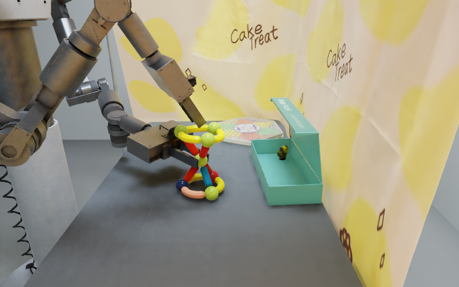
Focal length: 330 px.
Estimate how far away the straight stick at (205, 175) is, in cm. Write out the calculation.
Physical size ≈ 5.1 cm
Endpoints: (202, 166), (209, 186)
Size in pixels = √((209 - 202)² + (186 - 166)²) = 21 px
Distance from the camera = focal length · physical size / size in pixels = 330 · 5.1 / 21 = 80.1 cm
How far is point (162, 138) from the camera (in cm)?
85.3
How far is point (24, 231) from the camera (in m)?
1.936
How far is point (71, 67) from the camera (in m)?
0.634
